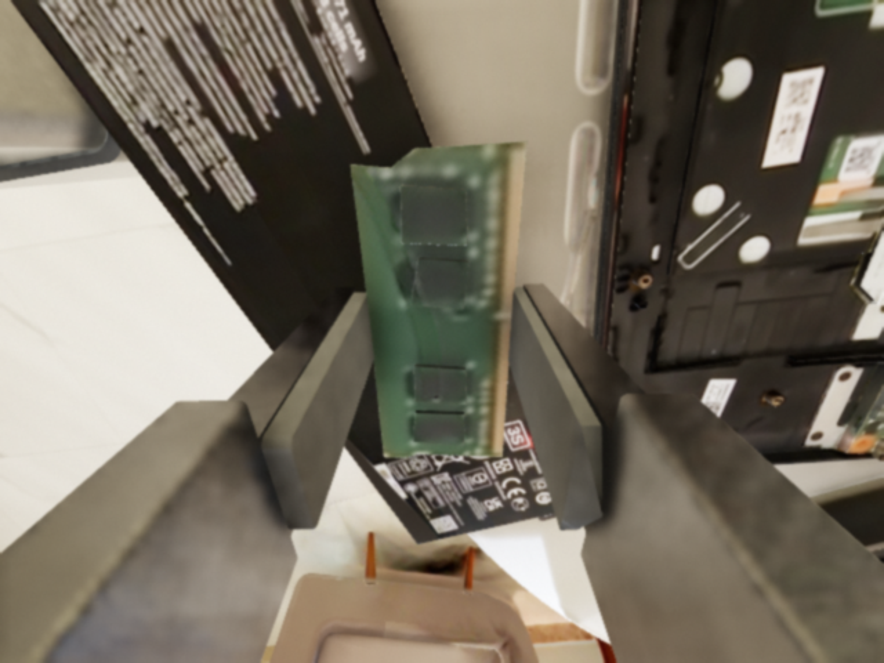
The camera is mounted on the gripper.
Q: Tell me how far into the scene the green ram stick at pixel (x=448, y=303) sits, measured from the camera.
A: 7.0 centimetres
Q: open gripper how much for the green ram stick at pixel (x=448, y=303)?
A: 2.9 centimetres
